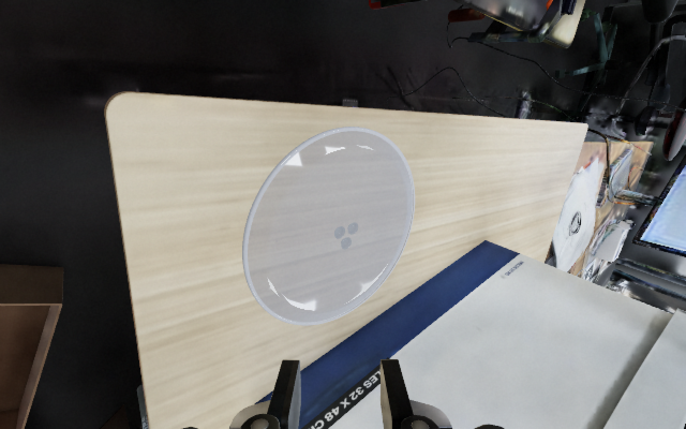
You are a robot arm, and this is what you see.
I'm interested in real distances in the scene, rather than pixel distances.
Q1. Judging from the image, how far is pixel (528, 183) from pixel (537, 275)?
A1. About 0.222 m.

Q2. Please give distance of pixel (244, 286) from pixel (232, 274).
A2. 0.023 m

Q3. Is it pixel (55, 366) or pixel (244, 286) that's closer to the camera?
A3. Pixel (244, 286) is nearer the lens.

